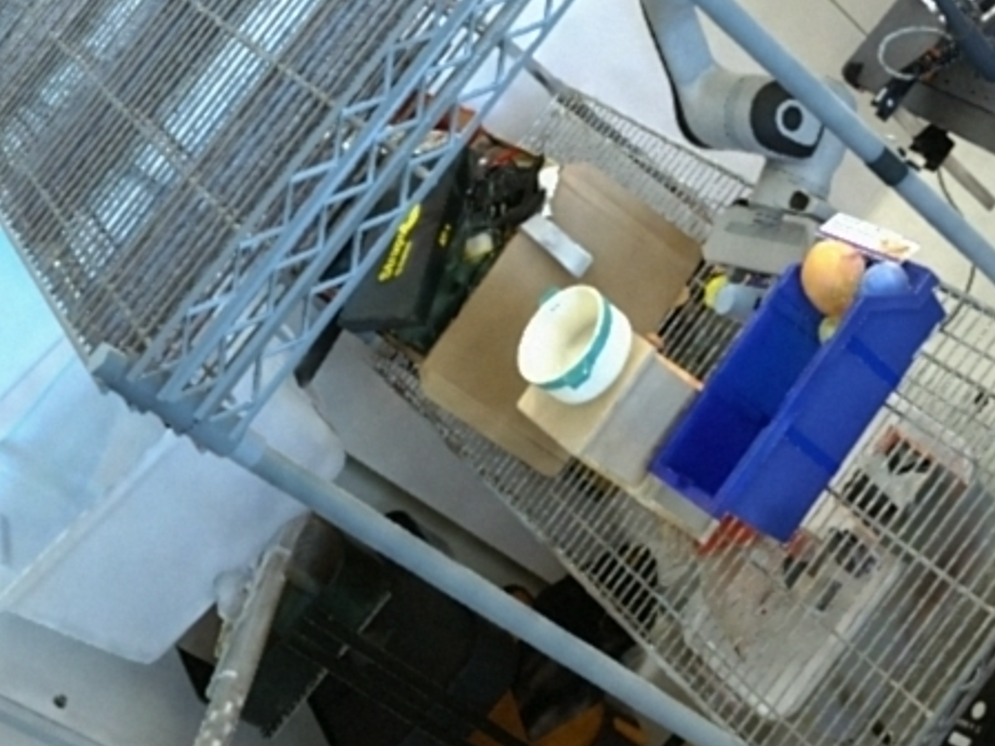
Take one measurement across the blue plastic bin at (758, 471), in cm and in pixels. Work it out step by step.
Actual span ≈ 28.6 cm
Edge pixels: (710, 515), (864, 295)
Apparent span = √((864 - 710)² + (515 - 295)²) = 269 px
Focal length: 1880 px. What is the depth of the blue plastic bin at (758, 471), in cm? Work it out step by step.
Distance from the camera = focal length × actual span / apparent span = 1880 × 28.6 / 269 = 199.9 cm
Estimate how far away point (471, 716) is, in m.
2.711
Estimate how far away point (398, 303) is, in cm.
243.2
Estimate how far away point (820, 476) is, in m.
2.073
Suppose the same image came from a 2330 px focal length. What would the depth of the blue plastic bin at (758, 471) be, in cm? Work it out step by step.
Distance from the camera = focal length × actual span / apparent span = 2330 × 28.6 / 269 = 247.7 cm
